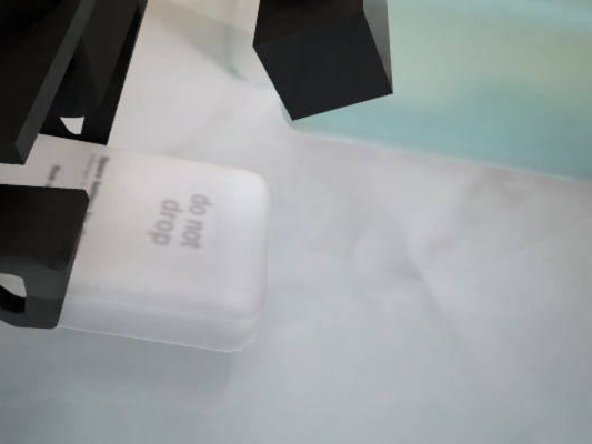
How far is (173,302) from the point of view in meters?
0.195

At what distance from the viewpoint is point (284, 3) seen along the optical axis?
0.442ft

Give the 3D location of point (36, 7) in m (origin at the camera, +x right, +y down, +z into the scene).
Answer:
(-0.057, -0.047, 0.135)

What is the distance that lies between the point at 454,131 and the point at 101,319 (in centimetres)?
20.0

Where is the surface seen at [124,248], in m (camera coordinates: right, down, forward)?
(-0.056, 0.009, 0.203)

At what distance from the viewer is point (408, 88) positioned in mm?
296

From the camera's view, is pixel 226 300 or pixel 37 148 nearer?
pixel 226 300

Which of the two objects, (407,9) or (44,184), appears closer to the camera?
(44,184)

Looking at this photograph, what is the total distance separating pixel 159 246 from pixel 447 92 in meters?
0.164

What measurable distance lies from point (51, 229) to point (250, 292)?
79mm

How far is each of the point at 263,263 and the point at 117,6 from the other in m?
0.092

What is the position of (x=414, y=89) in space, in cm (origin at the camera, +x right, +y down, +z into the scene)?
(5.6, -6.3, 29.6)

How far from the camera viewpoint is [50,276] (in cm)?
14.5

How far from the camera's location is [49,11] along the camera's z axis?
139 mm

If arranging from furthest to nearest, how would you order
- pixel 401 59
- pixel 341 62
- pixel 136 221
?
pixel 401 59 > pixel 136 221 > pixel 341 62

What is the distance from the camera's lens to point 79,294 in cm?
19.2

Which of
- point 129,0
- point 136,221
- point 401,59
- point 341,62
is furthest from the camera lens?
point 401,59

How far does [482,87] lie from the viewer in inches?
11.53

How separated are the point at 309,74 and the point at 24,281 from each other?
8.6cm

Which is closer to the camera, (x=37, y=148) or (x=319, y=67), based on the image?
(x=319, y=67)

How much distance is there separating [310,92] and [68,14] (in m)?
0.057

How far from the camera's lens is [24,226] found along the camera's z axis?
5.41 inches

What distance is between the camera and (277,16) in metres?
0.133
